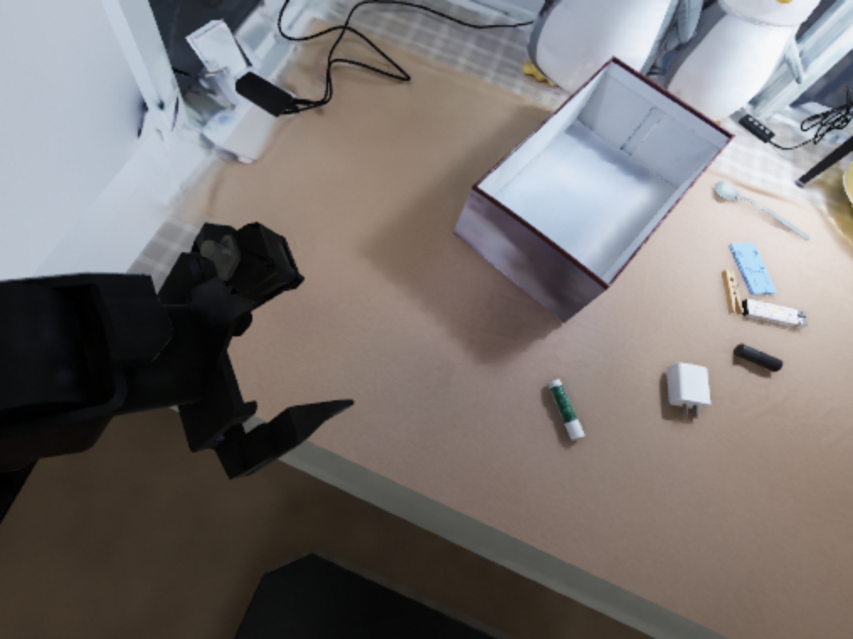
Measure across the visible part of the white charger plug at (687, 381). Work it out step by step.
Physical size ≈ 5.4 cm
Edge pixels: (686, 363), (690, 408)
Apparent size = sqrt((690 - 686)^2 + (408 - 363)^2) = 45 px
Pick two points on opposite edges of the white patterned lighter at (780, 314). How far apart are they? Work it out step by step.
Physical size ≈ 8.6 cm
Edge pixels: (742, 306), (807, 320)
Apparent size = sqrt((807 - 742)^2 + (320 - 306)^2) = 66 px
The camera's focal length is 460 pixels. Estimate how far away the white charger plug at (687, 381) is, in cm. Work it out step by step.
Depth = focal length * physical size / apparent size = 460 * 5.4 / 45 = 55.2 cm
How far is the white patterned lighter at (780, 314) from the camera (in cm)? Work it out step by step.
Depth = focal length * physical size / apparent size = 460 * 8.6 / 66 = 59.9 cm
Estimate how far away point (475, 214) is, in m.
0.565
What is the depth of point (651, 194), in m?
0.678
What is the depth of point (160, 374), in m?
0.229
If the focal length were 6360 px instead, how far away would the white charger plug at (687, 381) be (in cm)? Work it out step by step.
Depth = focal length * physical size / apparent size = 6360 * 5.4 / 45 = 763.2 cm
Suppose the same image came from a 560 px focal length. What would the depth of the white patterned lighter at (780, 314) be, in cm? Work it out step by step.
Depth = focal length * physical size / apparent size = 560 * 8.6 / 66 = 73.0 cm
